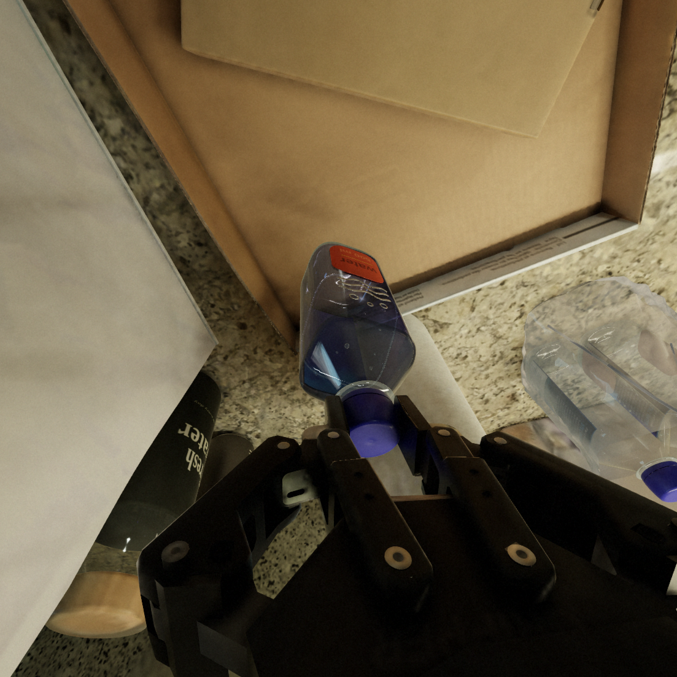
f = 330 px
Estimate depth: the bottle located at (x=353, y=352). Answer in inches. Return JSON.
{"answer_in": 6.7}
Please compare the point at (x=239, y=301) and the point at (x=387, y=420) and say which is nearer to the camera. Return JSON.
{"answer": "point at (x=387, y=420)"}
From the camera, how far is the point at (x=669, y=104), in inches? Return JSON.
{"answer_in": 10.9}
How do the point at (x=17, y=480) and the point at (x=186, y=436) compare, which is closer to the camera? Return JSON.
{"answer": "point at (x=17, y=480)"}
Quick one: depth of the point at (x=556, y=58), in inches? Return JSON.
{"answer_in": 8.0}
